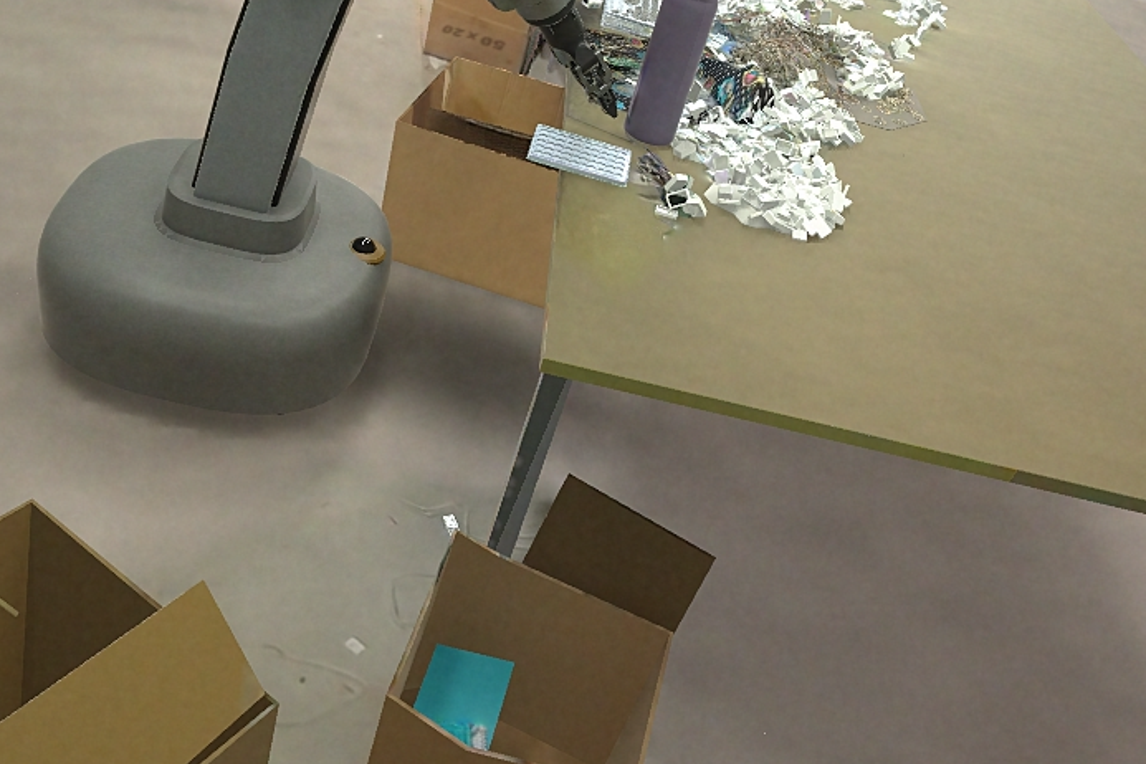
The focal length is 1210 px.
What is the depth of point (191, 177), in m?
1.966
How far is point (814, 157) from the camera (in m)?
1.681
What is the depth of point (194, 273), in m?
1.894
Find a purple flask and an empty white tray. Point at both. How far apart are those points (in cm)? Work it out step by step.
Purple flask: at (672, 45), depth ≈ 154.1 cm
Empty white tray: at (568, 151), depth ≈ 154.2 cm
Gap in the image plane ≈ 18.9 cm
Depth gap = 154.2 - 154.1 = 0.1 cm
Total distance = √(gap in the image plane² + depth gap²) = √(18.9² + 0.1²) = 18.9 cm
